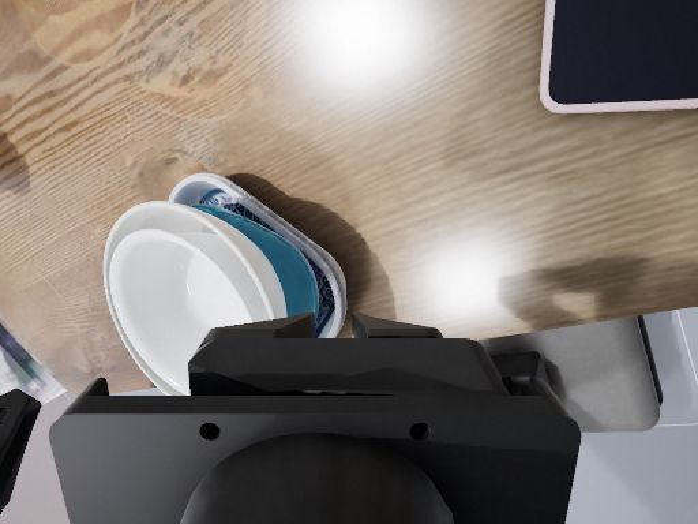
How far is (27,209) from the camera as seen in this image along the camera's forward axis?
1.498 ft

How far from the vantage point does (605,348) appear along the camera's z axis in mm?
790

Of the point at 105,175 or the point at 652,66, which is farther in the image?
the point at 105,175

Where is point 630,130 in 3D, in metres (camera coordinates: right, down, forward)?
(0.129, -0.060, 0.214)

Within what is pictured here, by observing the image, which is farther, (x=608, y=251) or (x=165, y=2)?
(x=165, y=2)

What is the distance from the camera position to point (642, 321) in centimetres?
84.4

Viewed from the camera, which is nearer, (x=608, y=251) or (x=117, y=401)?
(x=117, y=401)

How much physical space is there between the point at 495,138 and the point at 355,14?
3.98 inches

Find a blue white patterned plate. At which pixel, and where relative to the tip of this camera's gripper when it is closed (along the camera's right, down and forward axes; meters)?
[273,214], offset (-0.041, -0.056, 0.097)

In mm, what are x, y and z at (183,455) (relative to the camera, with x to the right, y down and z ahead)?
(-32, 37, 91)

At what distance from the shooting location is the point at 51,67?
0.374 metres

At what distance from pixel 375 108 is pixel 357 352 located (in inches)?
7.47

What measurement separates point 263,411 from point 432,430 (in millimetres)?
32

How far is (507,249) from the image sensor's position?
0.848ft

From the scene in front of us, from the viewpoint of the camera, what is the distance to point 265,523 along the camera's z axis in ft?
0.232

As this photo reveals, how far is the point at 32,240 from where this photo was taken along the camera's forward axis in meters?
0.473

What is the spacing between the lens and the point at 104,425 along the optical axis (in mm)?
89

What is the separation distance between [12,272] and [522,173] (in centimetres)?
53.3
